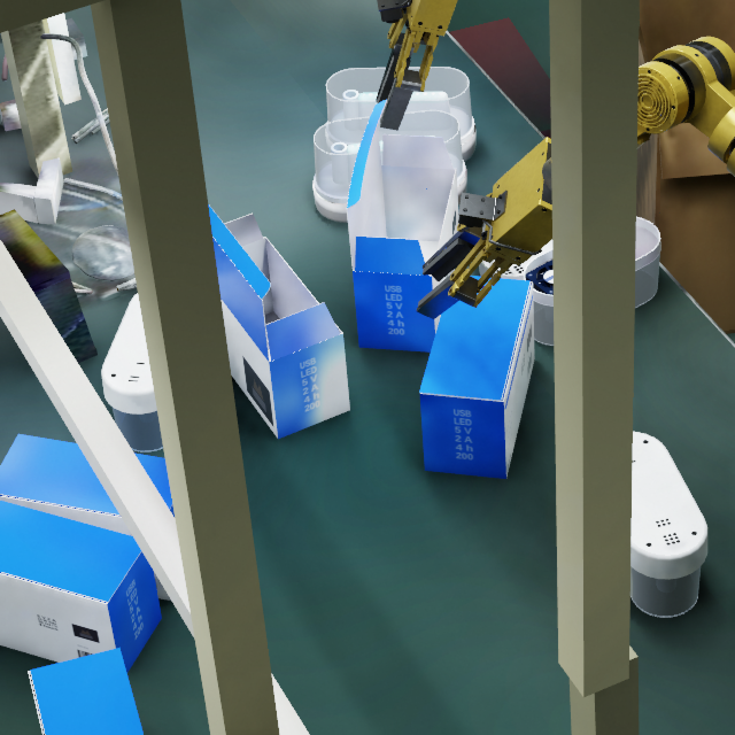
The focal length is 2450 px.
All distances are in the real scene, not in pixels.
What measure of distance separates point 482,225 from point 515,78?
1134mm

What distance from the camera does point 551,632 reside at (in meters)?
2.374

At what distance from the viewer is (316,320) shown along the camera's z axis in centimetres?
252.8

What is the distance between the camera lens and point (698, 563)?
233.7 centimetres

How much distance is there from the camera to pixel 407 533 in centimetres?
248.4

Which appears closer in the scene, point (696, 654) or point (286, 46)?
point (696, 654)

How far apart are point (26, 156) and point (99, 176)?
0.103 m

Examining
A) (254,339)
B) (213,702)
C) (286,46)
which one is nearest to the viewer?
(213,702)

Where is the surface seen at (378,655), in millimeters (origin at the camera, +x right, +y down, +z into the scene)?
(11, 278, 2366)

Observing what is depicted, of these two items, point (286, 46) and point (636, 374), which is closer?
point (636, 374)

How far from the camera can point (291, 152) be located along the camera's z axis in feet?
9.729

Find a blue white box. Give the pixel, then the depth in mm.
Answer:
(469, 357), 2507 mm

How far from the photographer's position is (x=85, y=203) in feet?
9.565

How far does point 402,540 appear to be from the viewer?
8.126 feet

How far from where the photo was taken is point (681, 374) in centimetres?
263.2

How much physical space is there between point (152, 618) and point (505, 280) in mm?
529

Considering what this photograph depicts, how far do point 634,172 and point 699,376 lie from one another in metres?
1.169

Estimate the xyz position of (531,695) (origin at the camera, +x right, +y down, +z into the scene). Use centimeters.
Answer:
(15.5, 31.0, 231.8)
